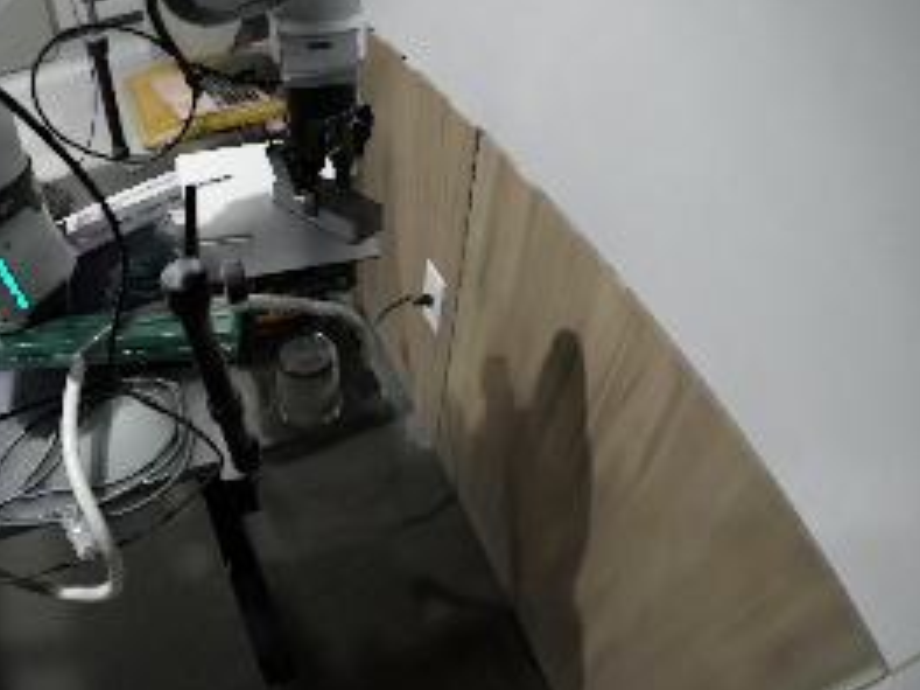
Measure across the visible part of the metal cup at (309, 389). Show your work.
Actual span: about 8.6 cm
Edge pixels: (309, 333), (309, 426)
Span in the image = 426 - 333 = 93 px
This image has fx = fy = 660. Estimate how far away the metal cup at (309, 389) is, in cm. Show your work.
Depth = focal length * actual span / span in the image = 660 * 8.6 / 93 = 61.0 cm
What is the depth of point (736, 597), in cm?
66.9
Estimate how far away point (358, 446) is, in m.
1.692
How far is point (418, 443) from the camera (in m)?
1.700
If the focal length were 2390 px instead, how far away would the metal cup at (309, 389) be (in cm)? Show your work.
Depth = focal length * actual span / span in the image = 2390 * 8.6 / 93 = 221.0 cm
